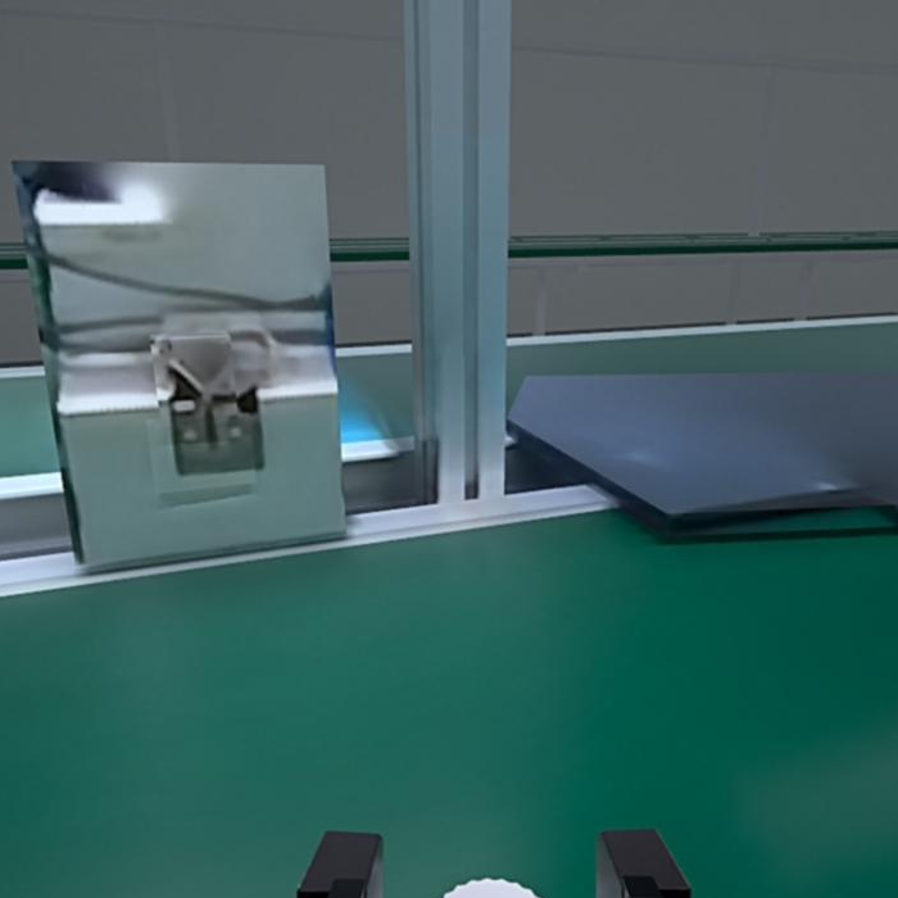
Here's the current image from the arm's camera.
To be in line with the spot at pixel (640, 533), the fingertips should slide 3.4 inches right.
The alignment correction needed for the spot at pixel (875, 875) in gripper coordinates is 3.9 inches right and 1.6 inches down.
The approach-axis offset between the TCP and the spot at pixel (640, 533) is 12.0 inches.
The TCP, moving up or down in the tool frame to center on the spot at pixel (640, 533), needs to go 1.2 inches up.
